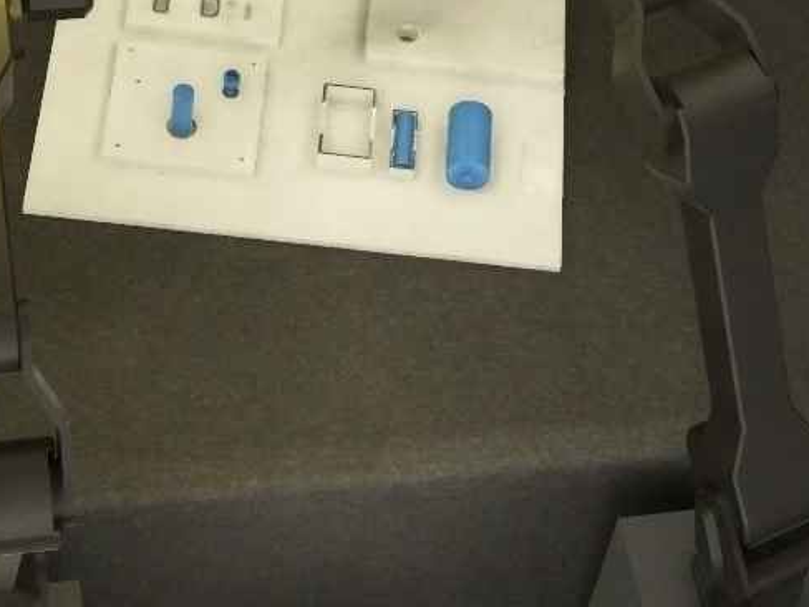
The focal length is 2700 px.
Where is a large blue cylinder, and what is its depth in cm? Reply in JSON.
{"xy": [469, 163], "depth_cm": 193.7}
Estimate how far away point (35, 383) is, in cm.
133.5
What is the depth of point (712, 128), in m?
1.591
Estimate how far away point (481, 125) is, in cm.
196.3
